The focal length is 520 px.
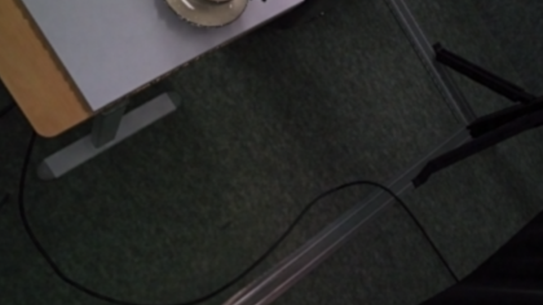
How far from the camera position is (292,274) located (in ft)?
5.243

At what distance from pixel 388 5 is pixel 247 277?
1.137 meters

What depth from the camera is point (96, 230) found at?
1.445 m

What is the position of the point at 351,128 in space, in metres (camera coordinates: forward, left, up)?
(1.793, -0.278, 0.084)

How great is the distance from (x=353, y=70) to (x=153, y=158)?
780mm

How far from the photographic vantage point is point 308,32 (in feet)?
5.924

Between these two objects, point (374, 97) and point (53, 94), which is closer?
point (53, 94)

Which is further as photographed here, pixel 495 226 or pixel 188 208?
pixel 495 226

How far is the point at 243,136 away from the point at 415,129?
2.185 ft

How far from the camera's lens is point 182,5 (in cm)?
99.4

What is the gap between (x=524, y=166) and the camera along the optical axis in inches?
80.35

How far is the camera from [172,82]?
62.99 inches

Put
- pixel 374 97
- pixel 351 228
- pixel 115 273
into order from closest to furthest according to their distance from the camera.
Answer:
pixel 115 273 < pixel 351 228 < pixel 374 97

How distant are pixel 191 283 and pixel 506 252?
113.0cm

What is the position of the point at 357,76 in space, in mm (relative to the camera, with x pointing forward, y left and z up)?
(1843, -310, 273)

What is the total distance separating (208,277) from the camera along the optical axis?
1528mm

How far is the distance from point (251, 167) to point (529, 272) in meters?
0.945

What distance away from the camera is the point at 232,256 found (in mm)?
1563

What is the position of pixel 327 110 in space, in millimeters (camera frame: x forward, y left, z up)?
(1774, -195, 146)

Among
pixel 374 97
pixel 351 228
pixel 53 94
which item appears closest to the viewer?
pixel 53 94

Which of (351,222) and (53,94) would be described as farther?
(351,222)

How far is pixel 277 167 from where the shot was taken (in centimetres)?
166.9

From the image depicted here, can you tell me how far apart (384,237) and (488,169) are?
0.545 meters
